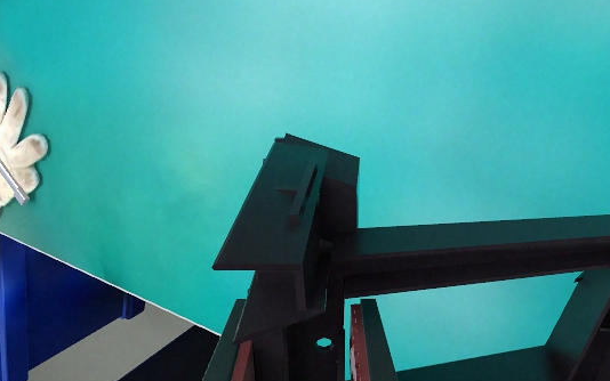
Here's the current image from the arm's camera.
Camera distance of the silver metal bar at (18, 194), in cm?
56.7
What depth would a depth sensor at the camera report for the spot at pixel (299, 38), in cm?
35.1
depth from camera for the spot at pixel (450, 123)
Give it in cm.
31.0
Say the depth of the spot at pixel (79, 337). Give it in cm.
115.9
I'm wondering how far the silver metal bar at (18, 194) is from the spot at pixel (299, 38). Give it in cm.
43.6
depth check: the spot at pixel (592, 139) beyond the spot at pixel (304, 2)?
nope
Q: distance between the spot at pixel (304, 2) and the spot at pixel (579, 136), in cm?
22.4
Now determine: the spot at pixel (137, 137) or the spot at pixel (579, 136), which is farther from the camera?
spot at pixel (137, 137)
